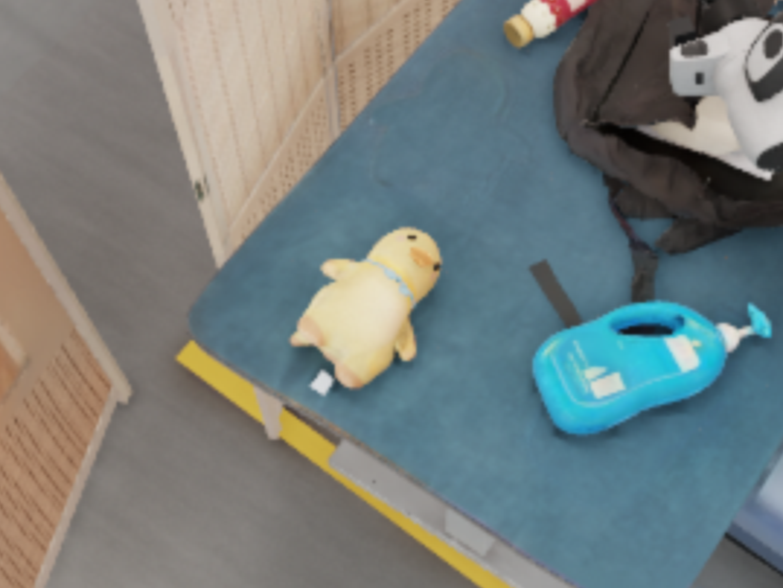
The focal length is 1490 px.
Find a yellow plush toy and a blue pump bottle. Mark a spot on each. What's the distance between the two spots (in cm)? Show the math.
Yellow plush toy: at (347, 312), depth ≈ 176.8 cm
Blue pump bottle: at (598, 397), depth ≈ 179.4 cm
Difference across the image ≈ 31.5 cm
Depth difference = 179.4 - 176.8 = 2.6 cm
Distance = √(difference across the image² + depth difference²) = √(31.5² + 2.6²) = 31.6 cm
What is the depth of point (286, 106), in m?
2.129
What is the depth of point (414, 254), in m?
1.808
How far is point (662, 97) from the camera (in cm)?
198.0
